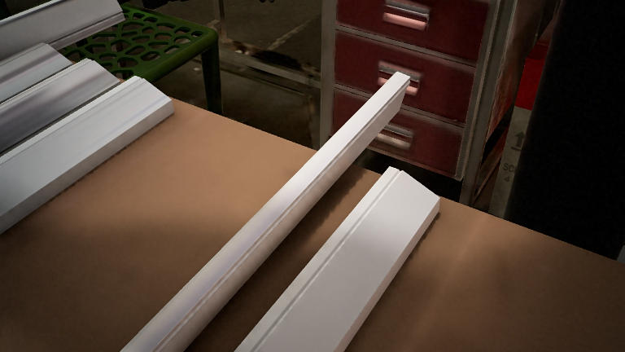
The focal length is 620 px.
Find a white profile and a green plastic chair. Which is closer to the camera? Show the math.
White profile: pixel (32, 160), depth ~ 34.3 cm
Green plastic chair: pixel (85, 46), depth ~ 116.0 cm
Compare the depths: 34.3 < 116.0
Closer to the camera: white profile
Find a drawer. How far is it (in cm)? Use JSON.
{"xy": [428, 137], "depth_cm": 127.8}
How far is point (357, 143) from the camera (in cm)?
35.7
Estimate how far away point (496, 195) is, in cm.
138.7
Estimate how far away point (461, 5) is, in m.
1.084
